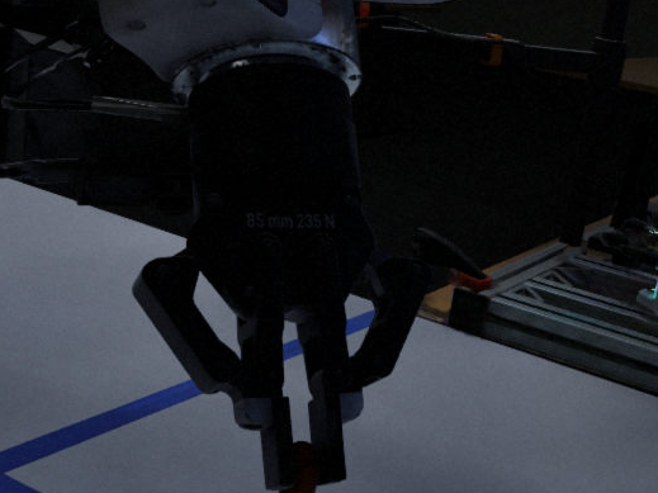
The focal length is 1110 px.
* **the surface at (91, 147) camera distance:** 21.6 in.
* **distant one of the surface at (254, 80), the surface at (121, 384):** The surface at (121, 384).
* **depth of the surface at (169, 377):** 34.5 in.
